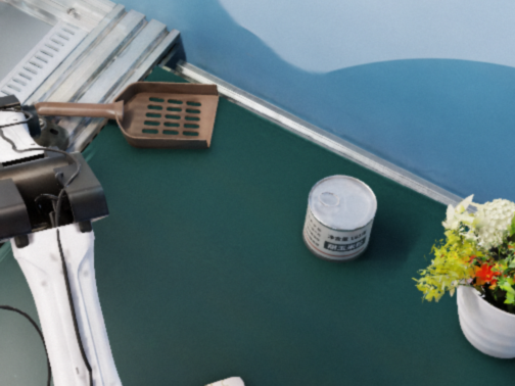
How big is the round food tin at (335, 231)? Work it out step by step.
True size ~ 9.5 cm
Edges: (328, 261), (348, 176)
Apparent size = sqrt((348 - 328)**2 + (261 - 176)**2) = 87 px
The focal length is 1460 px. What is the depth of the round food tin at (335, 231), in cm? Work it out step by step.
Depth = focal length * true size / apparent size = 1460 * 9.5 / 87 = 159.4 cm
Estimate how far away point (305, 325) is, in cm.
154.6
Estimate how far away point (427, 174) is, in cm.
174.3
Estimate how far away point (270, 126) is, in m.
1.71
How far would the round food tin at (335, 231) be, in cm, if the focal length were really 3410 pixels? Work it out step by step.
Depth = focal length * true size / apparent size = 3410 * 9.5 / 87 = 372.4 cm
